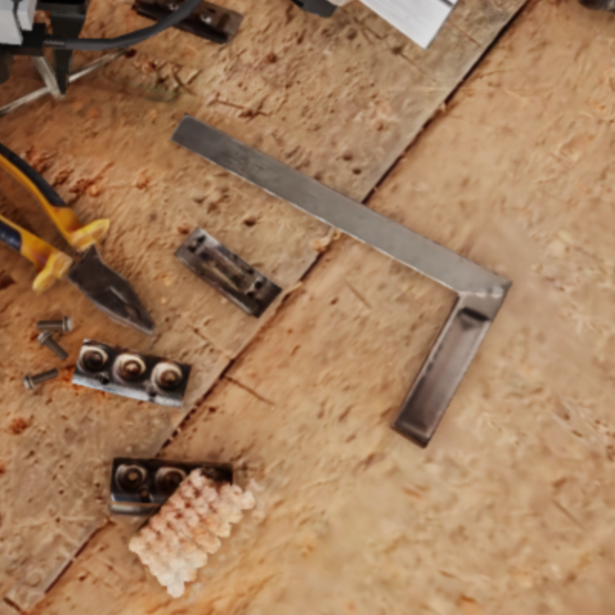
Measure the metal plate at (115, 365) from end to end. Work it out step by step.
Actual size: about 8.4 cm
Edge pixels: (78, 360), (186, 387)
Size in the image = sqrt((186 - 78)^2 + (387 - 360)^2) = 111 px
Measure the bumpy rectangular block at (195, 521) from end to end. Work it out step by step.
Actual size: about 8.0 cm
Edge pixels: (150, 571), (229, 485)
Size in the image = sqrt((229 - 150)^2 + (571 - 485)^2) = 117 px
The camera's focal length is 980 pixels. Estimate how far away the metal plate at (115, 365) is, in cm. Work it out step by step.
Distance from the camera = focal length * actual size / size in the image = 980 * 8.4 / 111 = 74.2 cm
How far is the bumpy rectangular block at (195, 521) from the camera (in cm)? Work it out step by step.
Distance from the camera = focal length * actual size / size in the image = 980 * 8.0 / 117 = 67.0 cm
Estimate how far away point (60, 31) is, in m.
0.583
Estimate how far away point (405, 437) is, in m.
0.730
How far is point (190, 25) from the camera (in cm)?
84.0
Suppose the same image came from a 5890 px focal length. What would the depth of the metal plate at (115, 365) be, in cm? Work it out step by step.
Distance from the camera = focal length * actual size / size in the image = 5890 * 8.4 / 111 = 445.7 cm
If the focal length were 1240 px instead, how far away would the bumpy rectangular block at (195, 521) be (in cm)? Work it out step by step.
Distance from the camera = focal length * actual size / size in the image = 1240 * 8.0 / 117 = 84.8 cm
